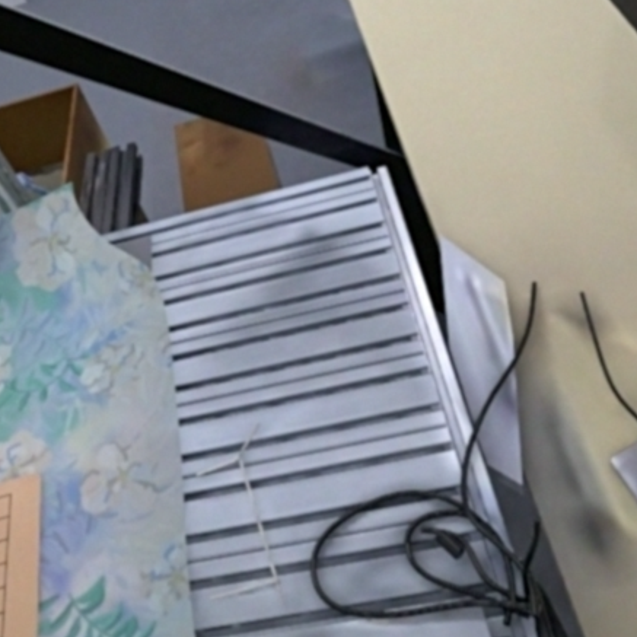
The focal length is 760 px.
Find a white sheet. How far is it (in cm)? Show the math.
Position in the image: (487, 299)
Endpoints: (449, 331), (509, 326)
Size in the image = sqrt((509 - 449)^2 + (331 - 326)^2) = 60 px
Real size ≈ 6.0 cm
Distance from the camera = focal length * real size / size in the image = 760 * 6.0 / 60 = 76.0 cm
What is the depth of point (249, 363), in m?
0.806
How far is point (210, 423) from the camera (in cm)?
77.1
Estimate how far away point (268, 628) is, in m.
0.636
